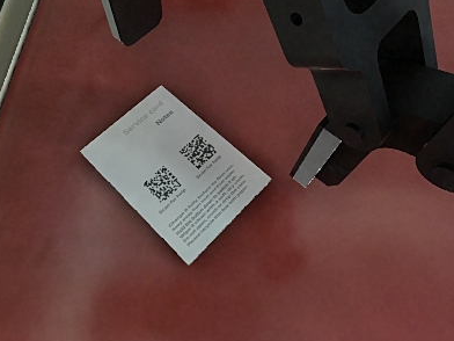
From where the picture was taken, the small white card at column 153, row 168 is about 15.9 centimeters away.
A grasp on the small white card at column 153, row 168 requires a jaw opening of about 7.0 centimeters.
